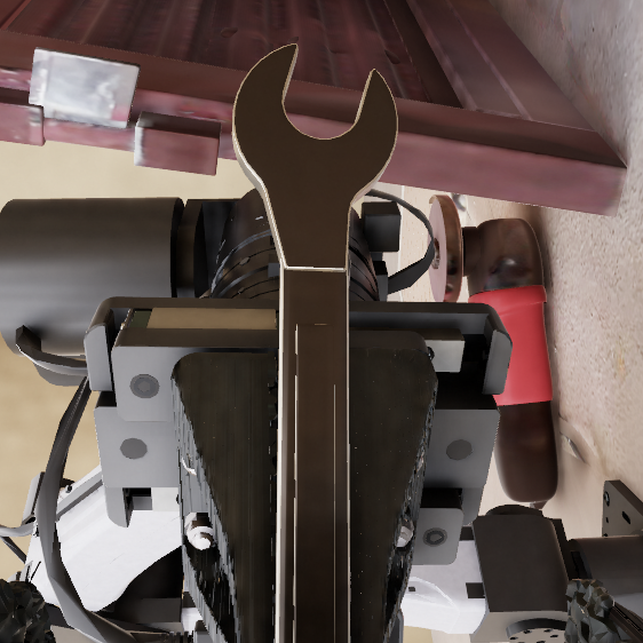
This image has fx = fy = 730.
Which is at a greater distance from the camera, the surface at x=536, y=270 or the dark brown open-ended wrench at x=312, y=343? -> The surface at x=536, y=270
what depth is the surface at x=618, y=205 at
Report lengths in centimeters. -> Roughly 59.0 centimetres
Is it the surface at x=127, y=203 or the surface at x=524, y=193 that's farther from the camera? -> The surface at x=524, y=193
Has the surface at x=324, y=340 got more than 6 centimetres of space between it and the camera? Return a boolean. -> True
